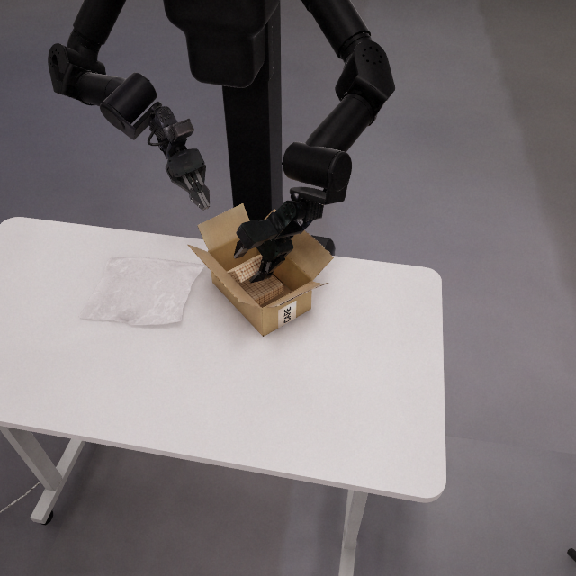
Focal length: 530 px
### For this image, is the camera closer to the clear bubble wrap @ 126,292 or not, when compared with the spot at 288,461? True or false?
false

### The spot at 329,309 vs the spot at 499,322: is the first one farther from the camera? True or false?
false

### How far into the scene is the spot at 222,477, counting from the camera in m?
about 1.77m

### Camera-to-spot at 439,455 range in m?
about 0.98m

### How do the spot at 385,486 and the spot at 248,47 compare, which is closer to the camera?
the spot at 385,486

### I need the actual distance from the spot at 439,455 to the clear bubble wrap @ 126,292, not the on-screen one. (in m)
about 0.79m

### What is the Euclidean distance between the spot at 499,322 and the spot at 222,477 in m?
about 1.34m

